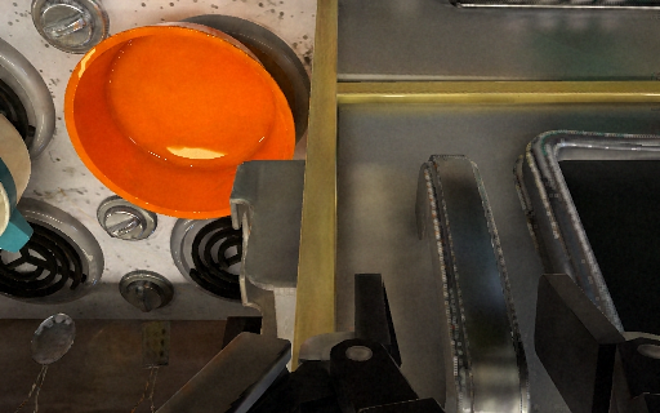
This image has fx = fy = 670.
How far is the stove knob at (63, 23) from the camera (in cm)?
47.1
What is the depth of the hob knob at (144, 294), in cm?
67.0
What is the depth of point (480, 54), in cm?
33.3
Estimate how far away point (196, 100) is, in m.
0.49
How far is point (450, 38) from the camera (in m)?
0.35
